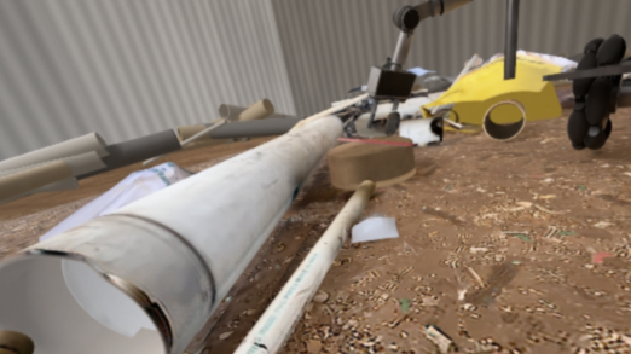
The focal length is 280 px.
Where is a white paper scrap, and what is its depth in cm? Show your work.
Position in the image: (383, 228)
Opposite edges: (351, 231), (396, 226)
Size in the image = √((396 - 351)² + (231 - 226)²) = 45 px
Actual size ≈ 5.9 cm
Distance from the camera = focal length × actual size / size in the image = 280 × 5.9 / 45 = 36.7 cm
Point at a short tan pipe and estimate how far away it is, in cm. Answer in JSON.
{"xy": [503, 132], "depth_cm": 80.2}
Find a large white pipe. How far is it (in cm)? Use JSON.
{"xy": [105, 326], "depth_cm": 22.7}
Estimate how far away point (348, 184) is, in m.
0.540
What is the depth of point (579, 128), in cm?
42.7
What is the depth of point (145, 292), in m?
0.159
